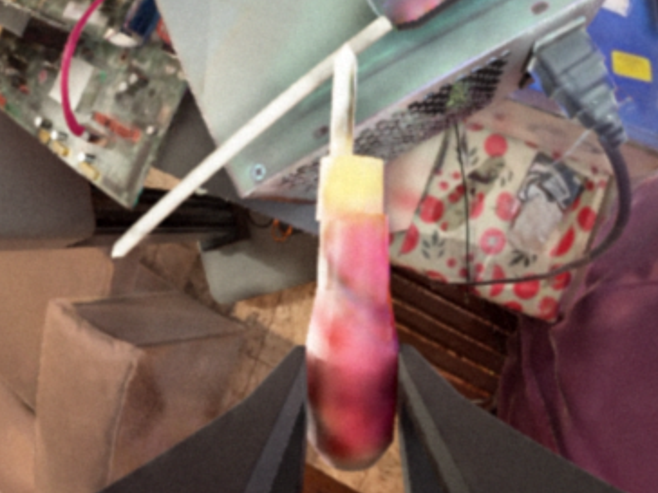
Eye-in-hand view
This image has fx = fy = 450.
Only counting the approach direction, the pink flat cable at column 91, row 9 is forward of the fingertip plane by 13.1 cm.
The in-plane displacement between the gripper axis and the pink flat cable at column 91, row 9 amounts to 13.7 cm to the left and 10.2 cm up.
